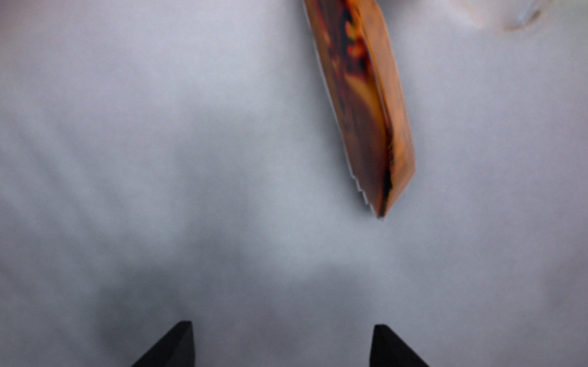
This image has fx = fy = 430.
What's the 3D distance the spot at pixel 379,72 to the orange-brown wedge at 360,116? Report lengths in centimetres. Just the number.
1.6
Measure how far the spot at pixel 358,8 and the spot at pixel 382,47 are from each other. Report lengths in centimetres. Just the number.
1.7
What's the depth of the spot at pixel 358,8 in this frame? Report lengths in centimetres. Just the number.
11.1
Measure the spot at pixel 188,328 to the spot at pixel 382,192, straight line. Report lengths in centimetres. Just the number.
7.4
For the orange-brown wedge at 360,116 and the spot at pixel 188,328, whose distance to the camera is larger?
orange-brown wedge at 360,116
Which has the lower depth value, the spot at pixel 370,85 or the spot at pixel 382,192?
spot at pixel 370,85
